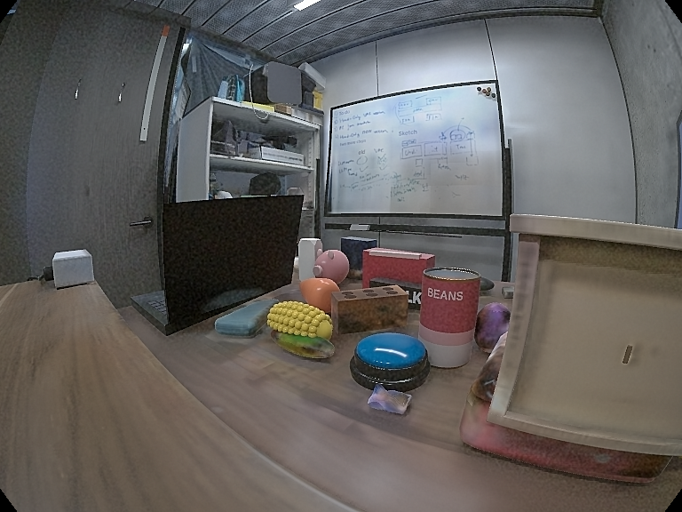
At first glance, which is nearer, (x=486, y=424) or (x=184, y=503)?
(x=184, y=503)

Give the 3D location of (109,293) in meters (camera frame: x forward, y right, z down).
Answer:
(1.236, -1.319, 0.215)

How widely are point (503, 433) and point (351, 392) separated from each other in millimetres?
148

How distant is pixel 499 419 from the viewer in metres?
0.117

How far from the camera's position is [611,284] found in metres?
0.082

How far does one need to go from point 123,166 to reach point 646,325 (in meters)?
1.891

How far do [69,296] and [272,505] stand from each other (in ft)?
1.274

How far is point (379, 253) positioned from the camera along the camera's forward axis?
1.823 ft

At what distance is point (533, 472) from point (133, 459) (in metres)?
0.231

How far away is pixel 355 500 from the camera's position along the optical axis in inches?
5.06

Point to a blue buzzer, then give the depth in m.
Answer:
(385,356), 0.257 m

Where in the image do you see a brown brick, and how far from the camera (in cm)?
(373, 300), 39.5 cm

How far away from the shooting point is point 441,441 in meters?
0.176

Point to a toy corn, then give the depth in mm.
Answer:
(313, 340), 314 mm

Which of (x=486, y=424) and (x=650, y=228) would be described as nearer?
(x=650, y=228)

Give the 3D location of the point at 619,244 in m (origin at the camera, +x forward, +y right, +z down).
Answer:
(0.078, 0.116, -0.005)

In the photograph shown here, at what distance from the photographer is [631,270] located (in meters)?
0.075

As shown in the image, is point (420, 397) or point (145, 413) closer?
point (145, 413)

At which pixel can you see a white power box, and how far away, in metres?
(77,264), 0.303 metres

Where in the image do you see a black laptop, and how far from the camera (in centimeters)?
(232, 255), 42.7 centimeters

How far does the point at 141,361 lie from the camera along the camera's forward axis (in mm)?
144

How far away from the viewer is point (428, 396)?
0.238m
